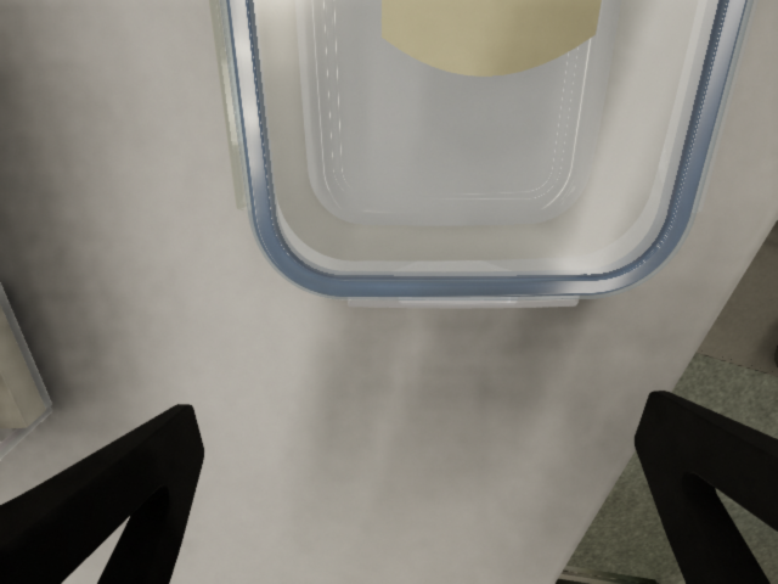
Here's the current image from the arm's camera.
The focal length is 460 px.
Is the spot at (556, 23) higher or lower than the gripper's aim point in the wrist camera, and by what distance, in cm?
up 7.0
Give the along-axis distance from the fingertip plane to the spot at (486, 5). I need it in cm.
2.1
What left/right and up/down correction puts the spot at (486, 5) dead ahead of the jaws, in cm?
right 1.0; up 7.2
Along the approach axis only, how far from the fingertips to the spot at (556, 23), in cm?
2.0
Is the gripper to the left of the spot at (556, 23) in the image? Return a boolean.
True
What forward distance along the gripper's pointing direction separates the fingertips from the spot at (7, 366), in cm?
5.1
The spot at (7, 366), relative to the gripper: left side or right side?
left
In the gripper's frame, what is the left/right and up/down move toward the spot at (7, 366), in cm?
left 13.0; down 2.5
